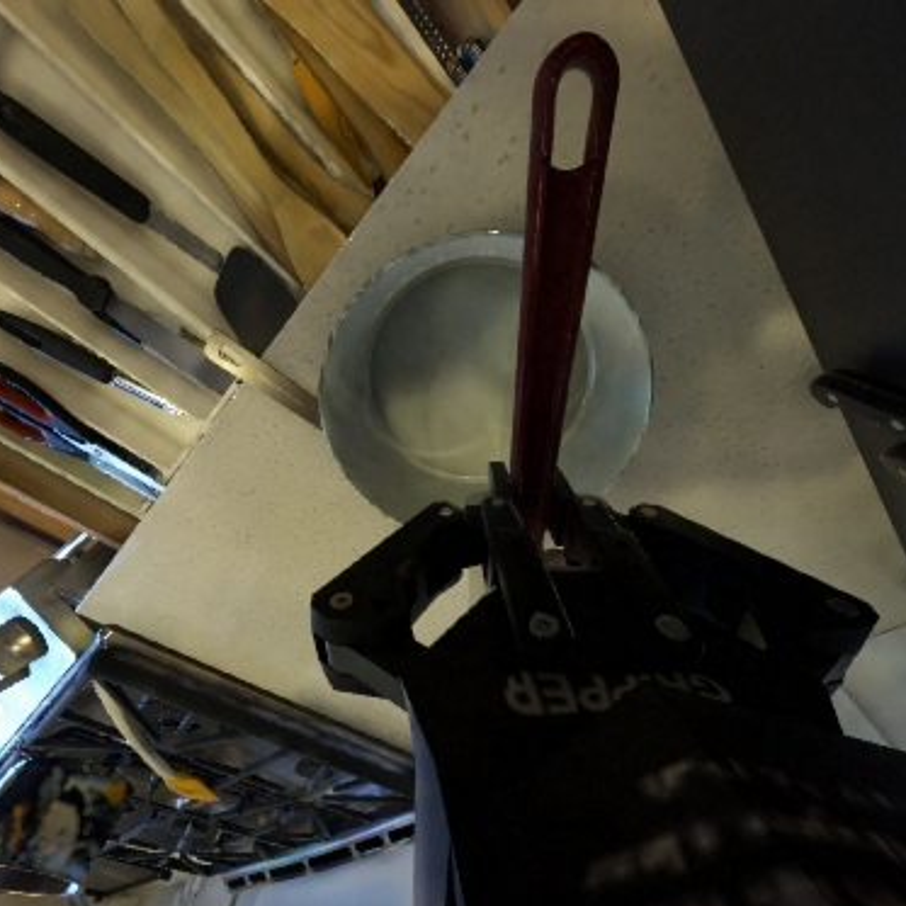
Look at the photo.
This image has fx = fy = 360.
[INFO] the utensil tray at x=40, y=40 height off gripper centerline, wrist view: 244 millimetres up.
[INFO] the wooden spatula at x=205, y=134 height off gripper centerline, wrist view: 200 millimetres up.
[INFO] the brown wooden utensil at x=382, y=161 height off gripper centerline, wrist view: 177 millimetres up.
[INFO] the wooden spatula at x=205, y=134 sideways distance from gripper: 226 millimetres to the left.
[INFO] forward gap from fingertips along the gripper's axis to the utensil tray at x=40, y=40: 182 millimetres.
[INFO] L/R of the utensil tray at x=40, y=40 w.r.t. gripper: Left.
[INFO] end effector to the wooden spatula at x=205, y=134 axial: 201 millimetres.
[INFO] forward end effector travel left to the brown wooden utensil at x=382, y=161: 182 millimetres.
